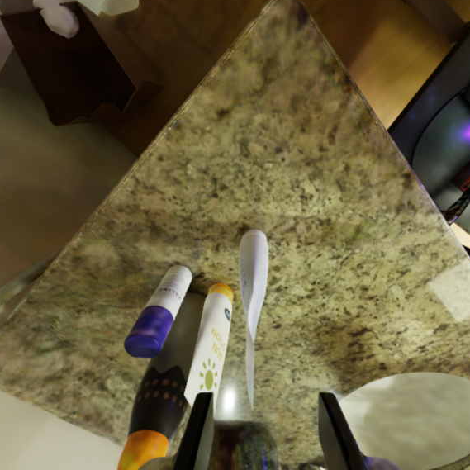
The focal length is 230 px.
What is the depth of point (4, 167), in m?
0.52
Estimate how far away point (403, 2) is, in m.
0.87
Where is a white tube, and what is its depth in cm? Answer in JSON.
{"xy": [216, 344], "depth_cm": 24.3}
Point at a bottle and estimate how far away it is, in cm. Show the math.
Pixel: (171, 284)
Opposite edges: (158, 285), (184, 296)
Apparent span = sqrt((184 - 158)^2 + (296 - 285)^2) = 28 px
True span: about 3.3 cm
Depth = focal length * true span / apparent span = 230 * 3.3 / 28 = 27.1 cm
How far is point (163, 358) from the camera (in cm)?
23.6
